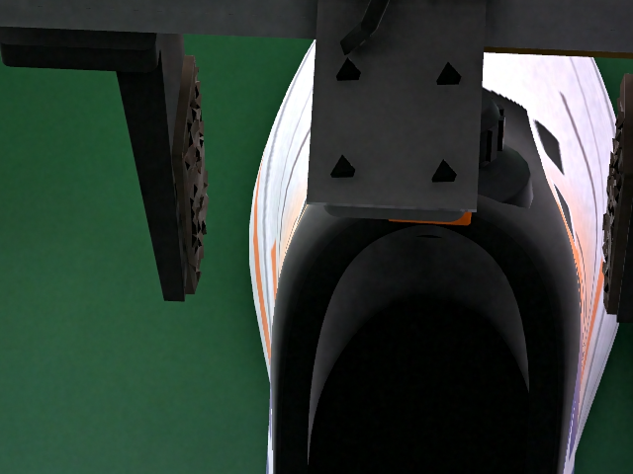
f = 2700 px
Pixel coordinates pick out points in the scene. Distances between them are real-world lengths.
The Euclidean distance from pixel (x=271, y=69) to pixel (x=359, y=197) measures thirty-three centimetres.
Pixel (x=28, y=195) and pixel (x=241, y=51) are eight centimetres apart.
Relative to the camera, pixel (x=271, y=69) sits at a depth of seventy-six centimetres.
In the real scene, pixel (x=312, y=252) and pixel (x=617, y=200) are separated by eight centimetres, point to point.
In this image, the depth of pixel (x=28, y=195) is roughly seventy-three centimetres.
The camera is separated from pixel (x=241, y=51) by seventy-six centimetres.
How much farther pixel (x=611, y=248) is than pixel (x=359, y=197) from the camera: eight centimetres.
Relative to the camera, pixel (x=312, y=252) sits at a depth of fifty-six centimetres.
